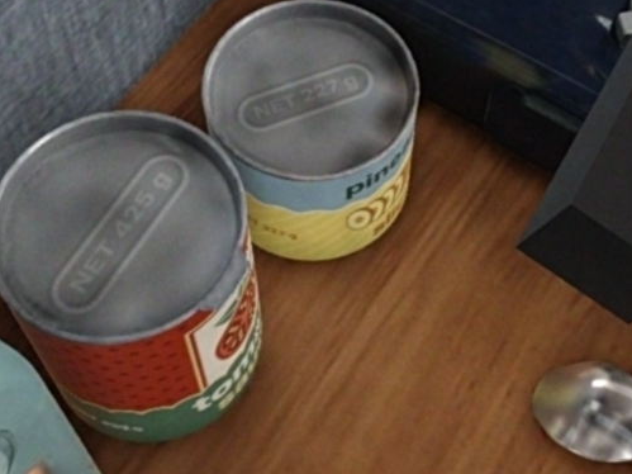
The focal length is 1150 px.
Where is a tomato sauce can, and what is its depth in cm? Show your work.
Location: (91, 213)
Edges: (29, 339), (246, 205)
Size in pixels = sqrt((246 - 29)^2 + (339 - 205)^2) = 255 px
Actual size: about 6.3 cm
Distance = focal length * actual size / size in pixels = 1150 * 6.3 / 255 = 28.4 cm
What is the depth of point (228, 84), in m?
0.358
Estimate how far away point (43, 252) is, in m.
0.295
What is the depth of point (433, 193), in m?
0.395
